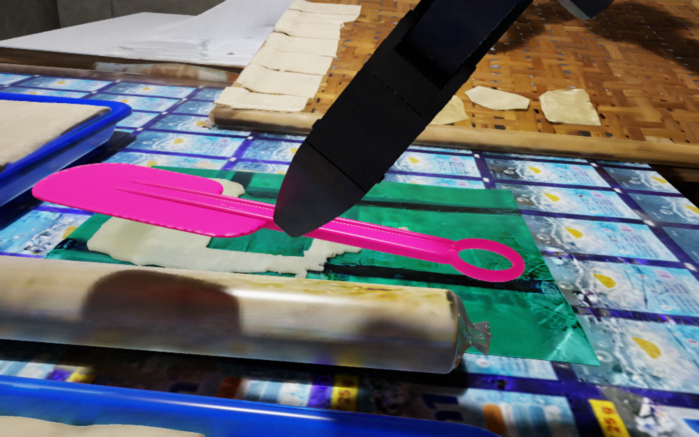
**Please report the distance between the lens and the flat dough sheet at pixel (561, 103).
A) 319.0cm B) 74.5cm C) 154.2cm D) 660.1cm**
B

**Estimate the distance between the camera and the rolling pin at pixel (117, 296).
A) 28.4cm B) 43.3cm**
A

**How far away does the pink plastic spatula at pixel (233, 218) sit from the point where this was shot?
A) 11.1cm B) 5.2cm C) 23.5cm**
C

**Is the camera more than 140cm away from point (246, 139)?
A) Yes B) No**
B

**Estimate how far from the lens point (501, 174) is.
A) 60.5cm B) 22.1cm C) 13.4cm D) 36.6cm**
A

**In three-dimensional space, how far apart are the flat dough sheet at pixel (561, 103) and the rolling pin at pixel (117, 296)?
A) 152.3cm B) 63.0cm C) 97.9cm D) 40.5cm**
B

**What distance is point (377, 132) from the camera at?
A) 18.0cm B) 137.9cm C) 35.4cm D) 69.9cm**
A

